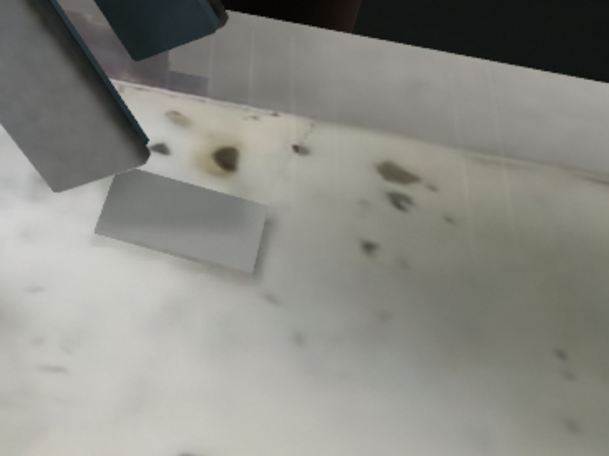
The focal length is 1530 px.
Question: Please give distance of the point at (445, 30) from the grey rectangular slab at (203, 221). A rough figure will do.
Answer: 144 centimeters

Question: Is the point at (367, 14) in front of the point at (201, 218), as seen from the camera? Yes or no?
Answer: no

Question: The point at (443, 35) farther than the grey rectangular slab at (203, 221) by? A rough figure will do.
Answer: 141 centimeters

Question: What distance is the point at (445, 30) from the camera at? A rough figure will do.
Answer: 173 centimeters

